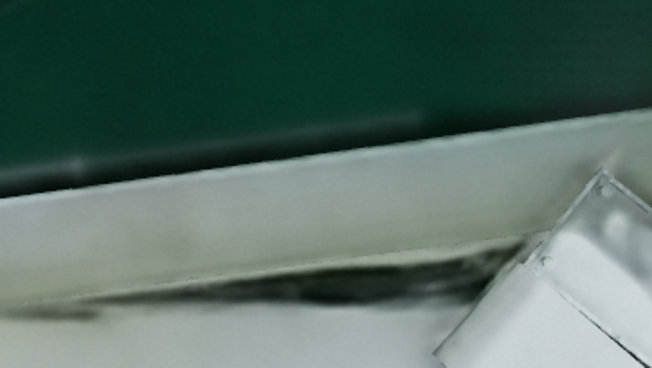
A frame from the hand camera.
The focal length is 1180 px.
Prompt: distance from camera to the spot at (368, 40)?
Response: 41.1 cm

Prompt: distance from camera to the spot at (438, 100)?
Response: 40.9 cm

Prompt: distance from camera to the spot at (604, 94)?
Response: 40.8 cm

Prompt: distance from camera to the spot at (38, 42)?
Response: 41.4 cm

